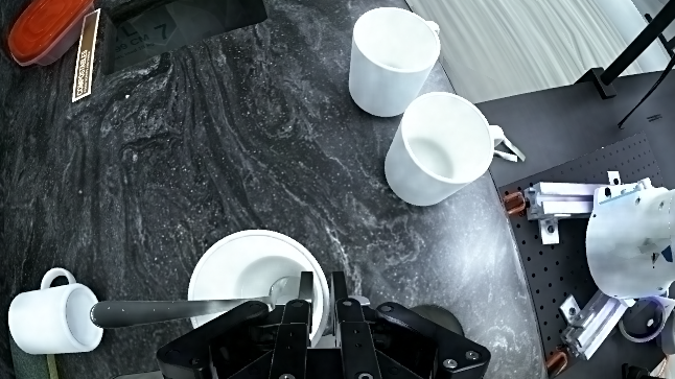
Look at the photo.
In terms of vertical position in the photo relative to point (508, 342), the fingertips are further up.
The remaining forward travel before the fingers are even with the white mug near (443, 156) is 5.5 in.
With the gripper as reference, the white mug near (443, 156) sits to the right.
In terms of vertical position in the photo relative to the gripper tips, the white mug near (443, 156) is further up.
